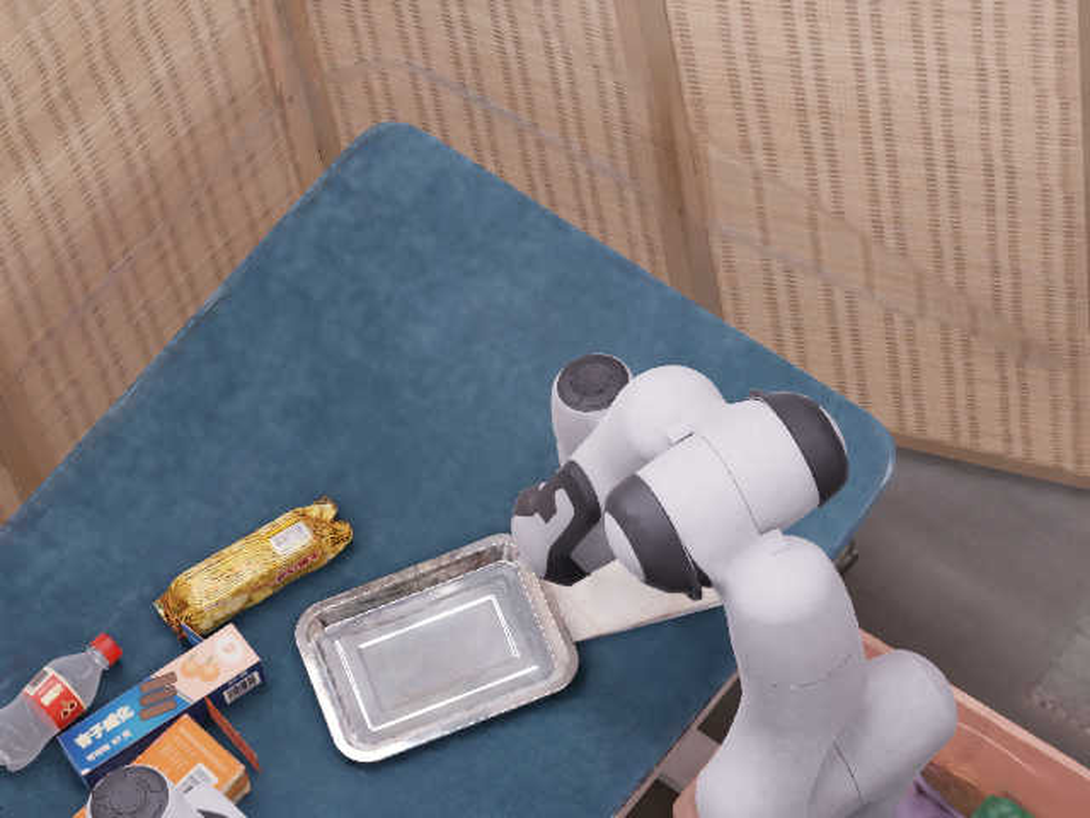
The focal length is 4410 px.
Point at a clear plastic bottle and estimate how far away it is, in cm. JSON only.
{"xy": [50, 685], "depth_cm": 438.1}
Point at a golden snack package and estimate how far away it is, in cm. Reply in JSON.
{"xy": [268, 570], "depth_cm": 443.0}
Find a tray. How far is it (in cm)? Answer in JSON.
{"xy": [489, 604], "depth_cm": 444.1}
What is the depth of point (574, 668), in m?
4.384
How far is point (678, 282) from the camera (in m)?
5.070
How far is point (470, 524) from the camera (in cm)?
448.9
